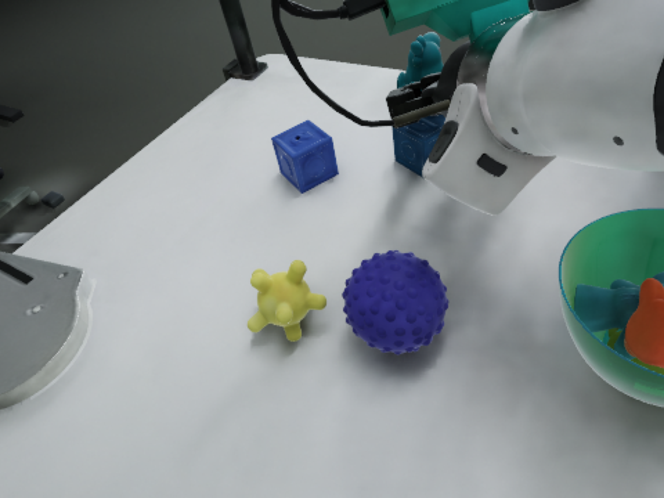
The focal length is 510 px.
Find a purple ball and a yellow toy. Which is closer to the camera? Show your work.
Purple ball: at (403, 306), depth ~ 37.5 cm
Yellow toy: at (296, 296), depth ~ 43.4 cm
Compare the depths: 37.5 < 43.4
Closer: purple ball
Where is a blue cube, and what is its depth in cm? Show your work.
Location: (311, 144)
Edge pixels: (292, 127), (320, 183)
Apparent size = sqrt((320 - 292)**2 + (183 - 127)**2) = 63 px
Actual size ~ 7.4 cm
Distance from the camera = focal length * actual size / apparent size = 510 * 7.4 / 63 = 59.9 cm
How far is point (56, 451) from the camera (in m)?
0.43
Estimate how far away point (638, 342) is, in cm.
31.8
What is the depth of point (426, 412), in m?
0.39
